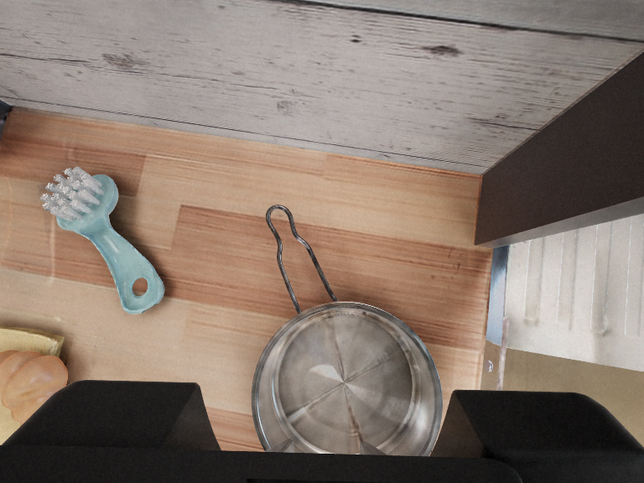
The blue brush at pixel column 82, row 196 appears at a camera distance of 0.197 meters.
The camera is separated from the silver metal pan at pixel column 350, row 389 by 0.204 meters.
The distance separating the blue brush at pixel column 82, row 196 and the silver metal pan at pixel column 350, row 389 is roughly 0.190 meters.
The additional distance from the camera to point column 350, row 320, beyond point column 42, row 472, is 0.173 meters.
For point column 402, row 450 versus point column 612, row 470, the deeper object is point column 402, row 450.
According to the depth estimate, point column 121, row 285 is 0.215 meters from the camera.
